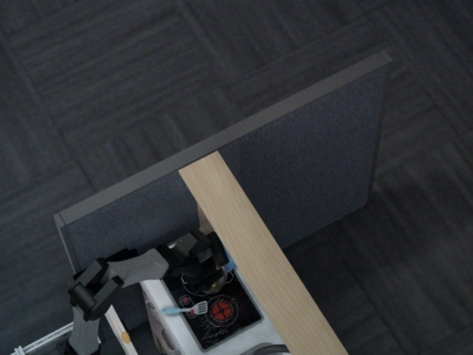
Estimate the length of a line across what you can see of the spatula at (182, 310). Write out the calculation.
Physical span ~ 10.9 cm
Opposite edges: (168, 313), (207, 306)
Span in the image = sqrt((207 - 168)**2 + (313 - 306)**2) = 40 px
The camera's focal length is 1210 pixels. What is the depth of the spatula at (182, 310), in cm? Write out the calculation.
Depth = focal length * physical span / span in the image = 1210 * 10.9 / 40 = 329.7 cm
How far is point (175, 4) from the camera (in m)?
4.58
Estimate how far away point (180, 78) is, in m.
4.42
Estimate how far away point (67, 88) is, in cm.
441.5
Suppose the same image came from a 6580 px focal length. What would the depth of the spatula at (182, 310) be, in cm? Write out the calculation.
Depth = focal length * physical span / span in the image = 6580 * 10.9 / 40 = 1793.0 cm
